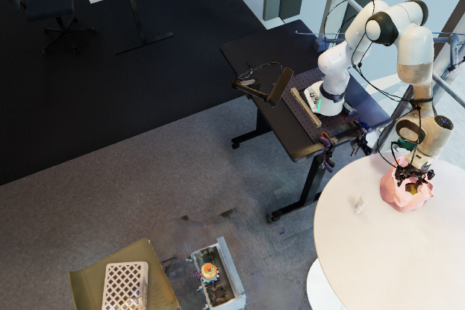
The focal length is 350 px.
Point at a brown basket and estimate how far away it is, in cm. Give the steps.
Location: (118, 290)
Opposite edges: (103, 291), (147, 293)
Apparent size = sqrt((147 - 103)^2 + (293 - 291)^2) = 44 px
Real size ≈ 21.0 cm
Depth = focal length * real size / apparent size = 350 * 21.0 / 44 = 167.0 cm
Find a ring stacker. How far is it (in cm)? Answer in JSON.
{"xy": [208, 278], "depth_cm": 198.5}
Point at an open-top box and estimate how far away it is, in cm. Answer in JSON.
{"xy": [228, 297], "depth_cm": 201.1}
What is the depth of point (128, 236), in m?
2.649
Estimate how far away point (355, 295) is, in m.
1.358
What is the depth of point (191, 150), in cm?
303.3
